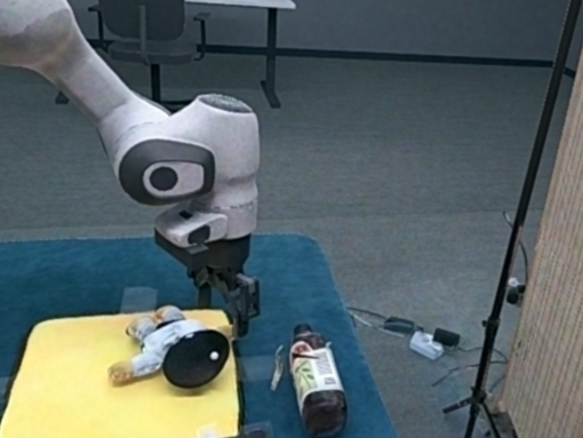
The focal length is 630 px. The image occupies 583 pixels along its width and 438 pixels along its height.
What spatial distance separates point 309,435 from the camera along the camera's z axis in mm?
816

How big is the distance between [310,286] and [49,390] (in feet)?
1.451

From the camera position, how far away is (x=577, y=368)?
1392 millimetres

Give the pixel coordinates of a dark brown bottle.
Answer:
[310,384]

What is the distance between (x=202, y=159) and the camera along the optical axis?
786 millimetres

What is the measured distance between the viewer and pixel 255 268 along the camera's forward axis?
1197 mm

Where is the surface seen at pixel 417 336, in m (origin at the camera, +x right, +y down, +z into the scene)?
(0.449, 0.415, 2.187)

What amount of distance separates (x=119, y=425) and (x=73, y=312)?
27.7 centimetres

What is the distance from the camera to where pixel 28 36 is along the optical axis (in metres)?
0.668

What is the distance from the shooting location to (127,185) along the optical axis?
0.782 meters

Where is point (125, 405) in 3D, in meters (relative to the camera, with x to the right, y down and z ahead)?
(-0.211, 0.243, 0.873)

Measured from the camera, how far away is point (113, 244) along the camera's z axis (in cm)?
126.1

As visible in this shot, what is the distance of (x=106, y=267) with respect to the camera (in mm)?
1186
